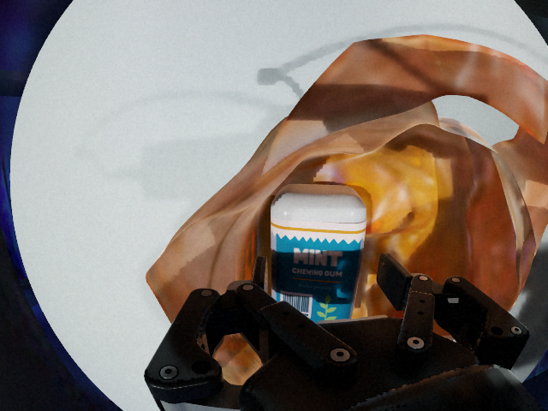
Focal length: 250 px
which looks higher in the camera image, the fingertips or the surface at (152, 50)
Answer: The surface at (152, 50) is higher in the camera image.
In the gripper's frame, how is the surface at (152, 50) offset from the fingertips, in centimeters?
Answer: The TCP reaches the surface at (152, 50) after a tool-frame translation of 14.5 centimeters to the left, 17.4 centimeters up and 5.7 centimeters forward.
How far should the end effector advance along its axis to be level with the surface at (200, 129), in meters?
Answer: Close to 0.045 meters.
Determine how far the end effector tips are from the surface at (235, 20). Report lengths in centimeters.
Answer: Looks like 19.8 centimeters.
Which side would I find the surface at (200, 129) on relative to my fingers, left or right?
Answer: That's left.
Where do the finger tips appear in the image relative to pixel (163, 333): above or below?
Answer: In the image, the finger tips are above pixel (163, 333).
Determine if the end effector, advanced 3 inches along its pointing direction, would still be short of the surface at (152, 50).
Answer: No.
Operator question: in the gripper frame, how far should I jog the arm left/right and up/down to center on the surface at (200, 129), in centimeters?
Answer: Go 9.2 centimeters to the left and 9.2 centimeters up.
